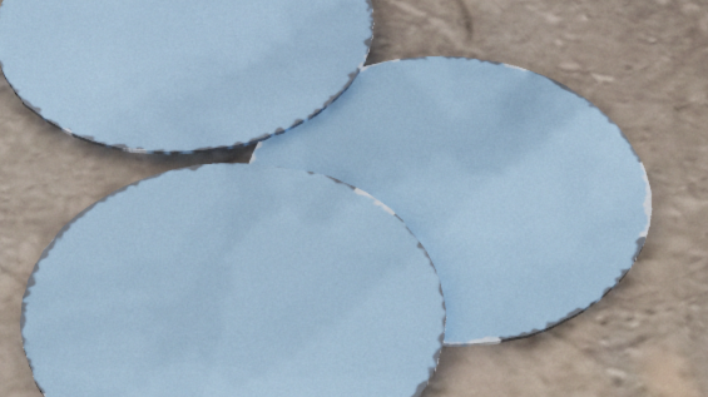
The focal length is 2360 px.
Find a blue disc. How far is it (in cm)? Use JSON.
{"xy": [217, 338], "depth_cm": 65.0}
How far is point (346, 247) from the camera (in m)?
0.669
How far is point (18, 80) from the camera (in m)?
0.718
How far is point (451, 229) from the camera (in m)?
0.676
